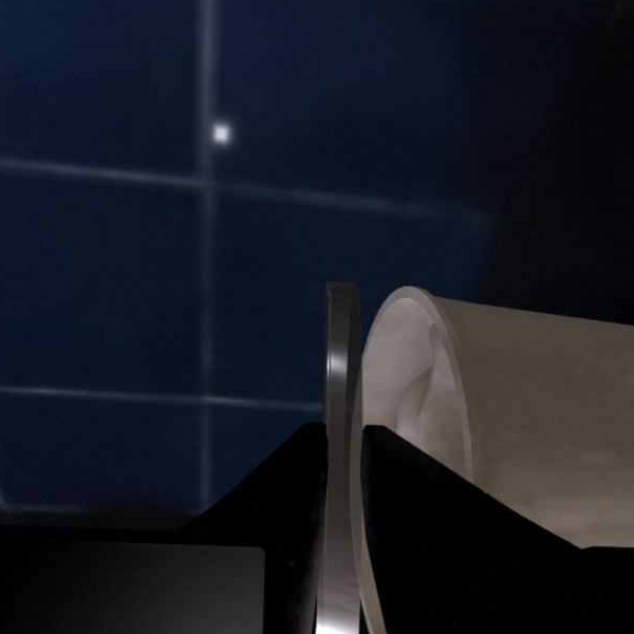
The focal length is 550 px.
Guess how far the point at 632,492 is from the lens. Around 12.4 centimetres.
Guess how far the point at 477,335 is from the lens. Around 13.8 centimetres.
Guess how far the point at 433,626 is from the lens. Around 6.6 centimetres.
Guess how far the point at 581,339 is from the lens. Around 14.8 centimetres.
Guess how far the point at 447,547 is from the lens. Around 6.2 centimetres.
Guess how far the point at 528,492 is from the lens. Around 11.8 centimetres.
